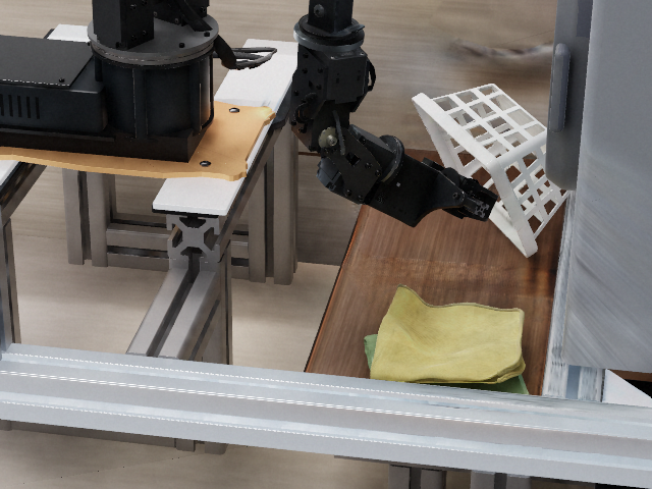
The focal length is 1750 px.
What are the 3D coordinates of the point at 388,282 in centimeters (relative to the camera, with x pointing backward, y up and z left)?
(-136.8, -3.0, -4.9)

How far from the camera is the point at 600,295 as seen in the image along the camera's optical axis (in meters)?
1.163

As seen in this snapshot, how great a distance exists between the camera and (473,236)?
4.711 feet

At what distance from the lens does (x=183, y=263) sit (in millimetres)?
1307

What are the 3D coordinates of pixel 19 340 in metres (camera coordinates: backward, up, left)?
(-1.409, -0.078, 0.247)

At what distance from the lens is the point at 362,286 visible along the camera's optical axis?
136.2cm

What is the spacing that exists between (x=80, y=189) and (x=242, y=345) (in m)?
0.229

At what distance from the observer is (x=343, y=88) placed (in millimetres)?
1200

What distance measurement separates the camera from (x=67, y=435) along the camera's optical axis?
55.28 inches

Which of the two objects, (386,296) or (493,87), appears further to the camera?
(493,87)

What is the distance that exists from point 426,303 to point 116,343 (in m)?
0.350

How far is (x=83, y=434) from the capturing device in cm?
140.0

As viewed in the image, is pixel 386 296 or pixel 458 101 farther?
pixel 458 101

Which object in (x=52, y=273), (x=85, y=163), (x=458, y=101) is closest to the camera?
(x=85, y=163)

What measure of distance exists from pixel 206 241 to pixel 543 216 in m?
0.282

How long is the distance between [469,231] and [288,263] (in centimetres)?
22.9

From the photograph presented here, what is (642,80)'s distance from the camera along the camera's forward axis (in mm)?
1085
